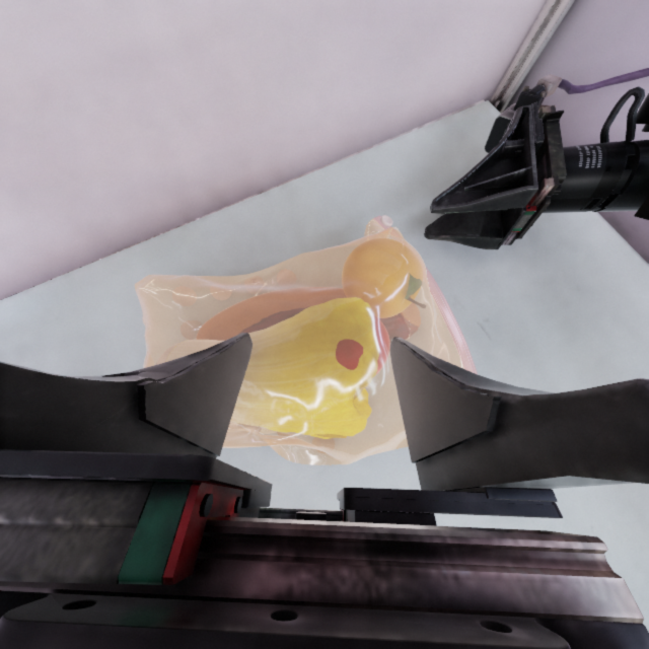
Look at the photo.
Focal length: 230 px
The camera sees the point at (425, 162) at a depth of 349 mm.
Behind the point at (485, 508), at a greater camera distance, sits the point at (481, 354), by 212 mm.
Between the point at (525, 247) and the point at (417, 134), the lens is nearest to the point at (525, 247).
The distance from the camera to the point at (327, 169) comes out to 347 mm.
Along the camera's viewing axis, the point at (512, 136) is 231 mm out.
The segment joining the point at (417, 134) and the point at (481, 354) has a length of 350 mm.
